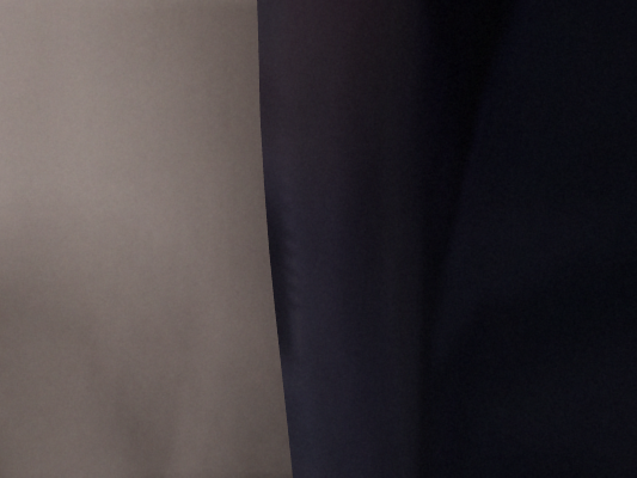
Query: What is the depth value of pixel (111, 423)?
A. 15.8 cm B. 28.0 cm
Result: A. 15.8 cm
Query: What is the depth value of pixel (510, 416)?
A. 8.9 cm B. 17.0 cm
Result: B. 17.0 cm
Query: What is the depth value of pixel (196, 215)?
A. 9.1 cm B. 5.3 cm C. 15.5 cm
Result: C. 15.5 cm
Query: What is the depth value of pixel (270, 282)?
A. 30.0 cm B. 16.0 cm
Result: B. 16.0 cm
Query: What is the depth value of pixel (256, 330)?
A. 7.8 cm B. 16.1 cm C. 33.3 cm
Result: B. 16.1 cm
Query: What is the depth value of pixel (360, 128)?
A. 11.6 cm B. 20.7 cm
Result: A. 11.6 cm
